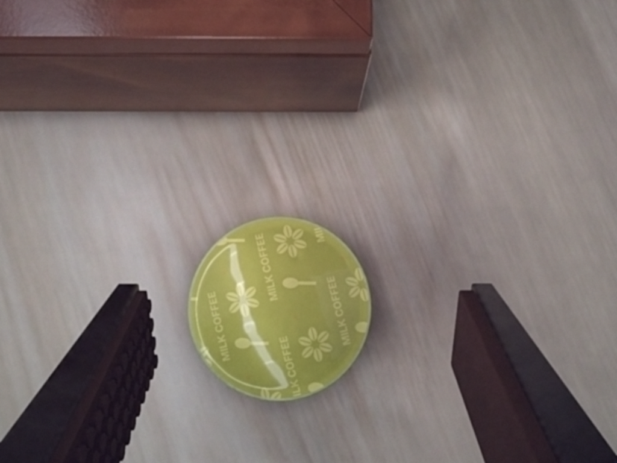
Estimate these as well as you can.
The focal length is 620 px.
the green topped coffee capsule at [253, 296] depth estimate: 181 millimetres
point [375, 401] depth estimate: 213 millimetres
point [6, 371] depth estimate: 215 millimetres
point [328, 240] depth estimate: 185 millimetres
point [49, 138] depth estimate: 226 millimetres
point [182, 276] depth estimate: 219 millimetres
